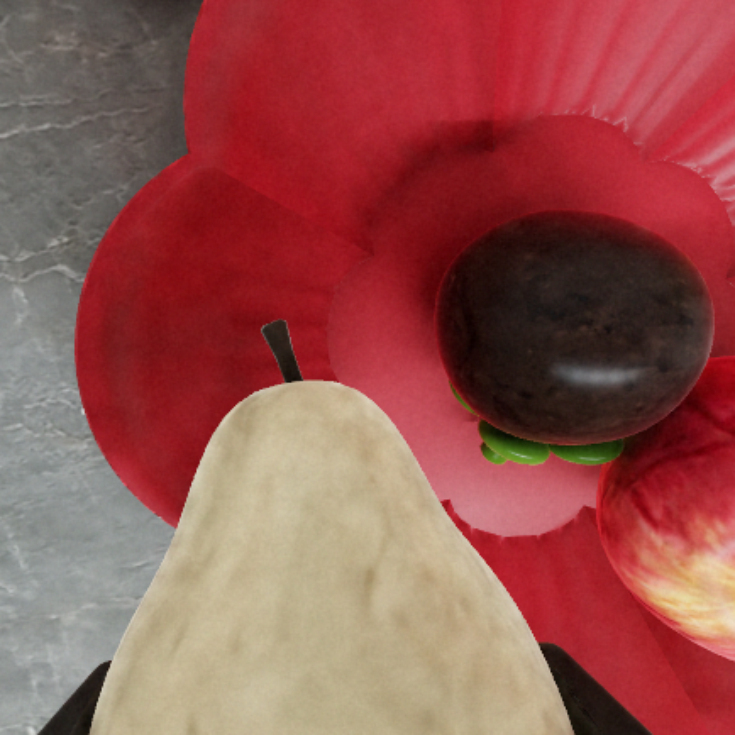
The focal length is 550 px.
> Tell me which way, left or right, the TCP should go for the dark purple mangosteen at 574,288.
Right
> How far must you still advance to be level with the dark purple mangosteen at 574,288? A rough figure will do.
5 cm
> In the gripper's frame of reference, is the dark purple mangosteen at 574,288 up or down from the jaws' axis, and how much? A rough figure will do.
Up 5 cm
